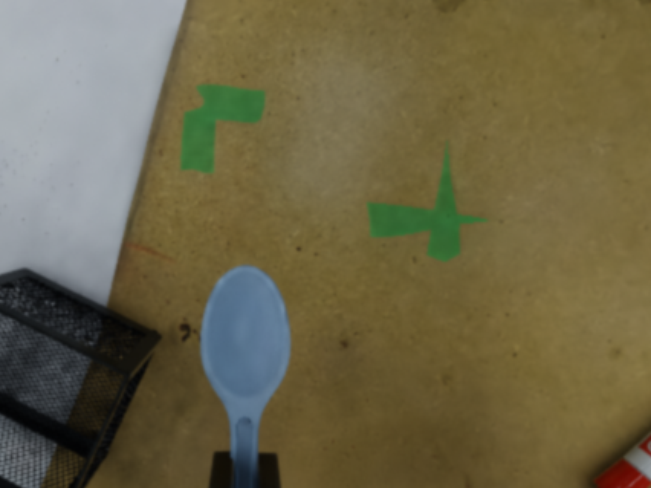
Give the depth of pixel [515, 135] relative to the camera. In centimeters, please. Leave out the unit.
27.6

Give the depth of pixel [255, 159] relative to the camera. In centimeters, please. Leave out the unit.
25.7

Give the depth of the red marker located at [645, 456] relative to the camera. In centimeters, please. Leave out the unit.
29.5

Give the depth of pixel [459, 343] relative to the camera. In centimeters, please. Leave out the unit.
28.8

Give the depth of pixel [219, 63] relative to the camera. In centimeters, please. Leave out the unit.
24.7

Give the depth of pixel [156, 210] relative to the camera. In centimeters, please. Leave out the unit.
25.3

